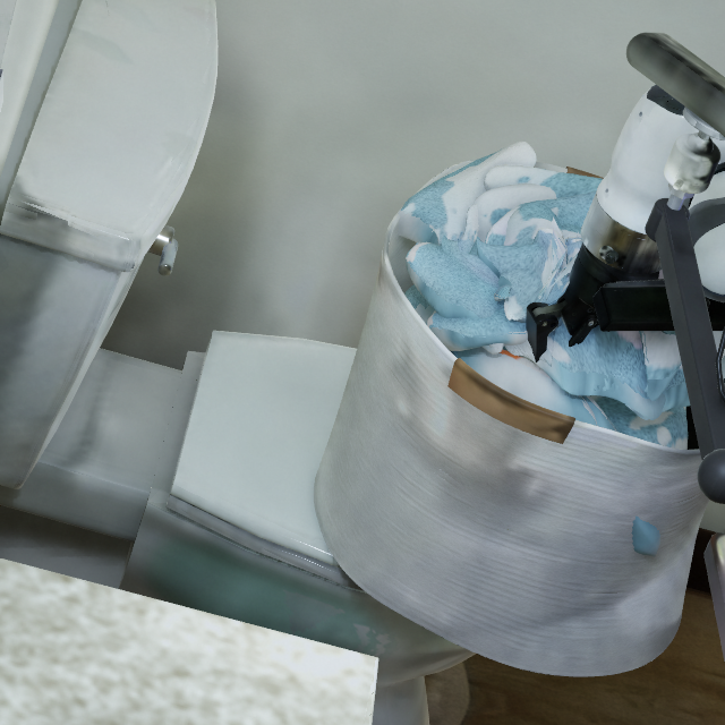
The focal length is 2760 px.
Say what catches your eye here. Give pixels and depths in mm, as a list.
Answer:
- white basket (537, 559): 2738 mm

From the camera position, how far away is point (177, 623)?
7.119 ft

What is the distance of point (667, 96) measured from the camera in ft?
8.154

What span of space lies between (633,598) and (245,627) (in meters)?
0.734

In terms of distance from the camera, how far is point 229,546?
2926mm

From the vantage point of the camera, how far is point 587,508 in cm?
268.5

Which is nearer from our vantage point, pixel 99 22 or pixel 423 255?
pixel 423 255

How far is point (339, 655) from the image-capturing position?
7.196 ft

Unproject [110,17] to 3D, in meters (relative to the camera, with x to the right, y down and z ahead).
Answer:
(-0.262, -0.359, 2.878)

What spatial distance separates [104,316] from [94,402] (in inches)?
14.40

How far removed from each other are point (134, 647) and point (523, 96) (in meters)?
1.320

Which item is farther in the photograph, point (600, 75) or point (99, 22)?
point (600, 75)

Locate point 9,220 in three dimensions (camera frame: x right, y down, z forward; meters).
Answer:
(-0.332, -0.134, 2.603)

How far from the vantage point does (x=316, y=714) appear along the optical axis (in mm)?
2135

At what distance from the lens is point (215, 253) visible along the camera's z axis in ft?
11.333

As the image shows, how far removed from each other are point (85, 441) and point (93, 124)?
42.0 cm

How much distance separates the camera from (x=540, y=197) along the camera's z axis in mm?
2814

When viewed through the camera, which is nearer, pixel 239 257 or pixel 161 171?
pixel 161 171
